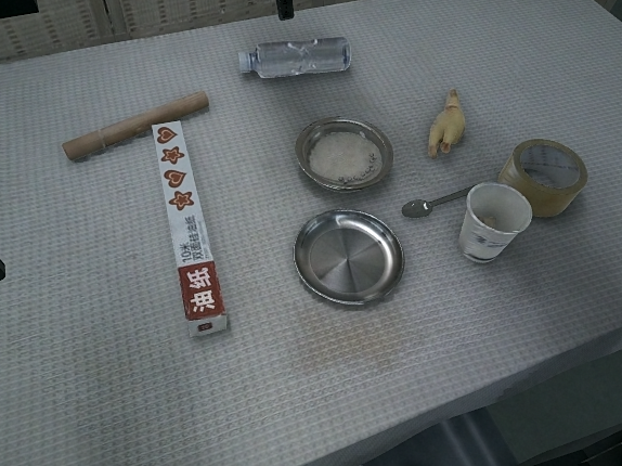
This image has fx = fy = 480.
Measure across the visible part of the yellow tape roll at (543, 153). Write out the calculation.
Real size ≈ 10.1 cm
Edge pixels: (513, 149), (573, 200)
Size in the image = √((573 - 513)² + (200 - 149)²) = 79 px
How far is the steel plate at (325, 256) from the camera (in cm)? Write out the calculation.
Real size ≈ 14.2 cm
Edge pixels: (292, 256), (404, 256)
Size in the image = 404 - 292 = 112 px
Depth = focal length · real size / size in the image = 480 · 14.2 / 112 = 60.9 cm
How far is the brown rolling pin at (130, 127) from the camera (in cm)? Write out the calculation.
Real size ≈ 22.4 cm
Edge pixels: (65, 153), (207, 97)
Size in the image = √((207 - 65)² + (153 - 97)²) = 153 px
Depth = focal length · real size / size in the image = 480 · 22.4 / 153 = 70.3 cm
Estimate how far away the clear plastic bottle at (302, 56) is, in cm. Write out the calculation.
Real size ≈ 16.5 cm
Edge pixels: (250, 61), (351, 52)
Size in the image = √((351 - 250)² + (61 - 52)²) = 101 px
Depth = focal length · real size / size in the image = 480 · 16.5 / 101 = 78.4 cm
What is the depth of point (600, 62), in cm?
86.2
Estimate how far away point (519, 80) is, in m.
0.828
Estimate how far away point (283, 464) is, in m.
0.489
